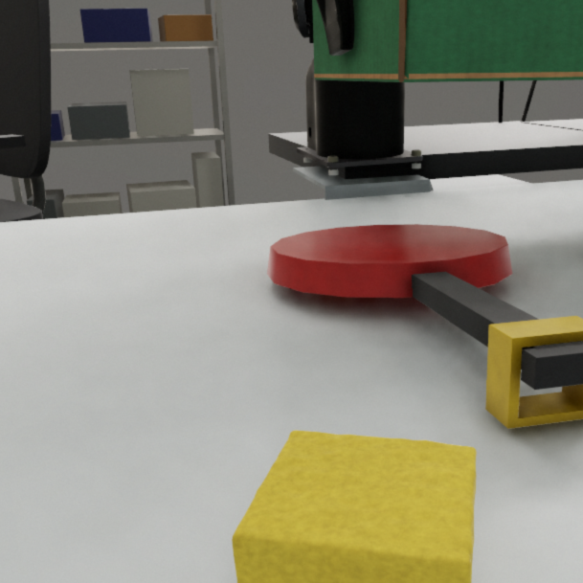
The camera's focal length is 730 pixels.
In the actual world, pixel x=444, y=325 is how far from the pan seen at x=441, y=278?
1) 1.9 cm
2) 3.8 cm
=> 1
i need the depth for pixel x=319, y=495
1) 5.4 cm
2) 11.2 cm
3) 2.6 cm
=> 2
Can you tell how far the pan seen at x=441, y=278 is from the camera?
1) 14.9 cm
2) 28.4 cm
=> 2
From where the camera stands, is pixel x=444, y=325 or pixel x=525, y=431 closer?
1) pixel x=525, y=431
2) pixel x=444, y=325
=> 1
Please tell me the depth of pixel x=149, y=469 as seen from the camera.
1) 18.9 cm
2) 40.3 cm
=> 1
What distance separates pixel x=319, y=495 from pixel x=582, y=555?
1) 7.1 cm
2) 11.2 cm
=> 1
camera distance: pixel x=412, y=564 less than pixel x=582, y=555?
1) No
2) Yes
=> 2
